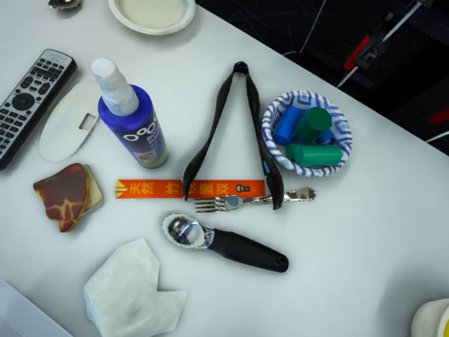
### i wonder if the black handled utensil located at (x=198, y=235) is wider than 7.4 cm
Answer in JSON.
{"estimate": false}

### Whats the length of the black handled utensil located at (x=198, y=235)
Answer in centimeters. Roughly is fine. Answer in JSON.
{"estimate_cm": 18}

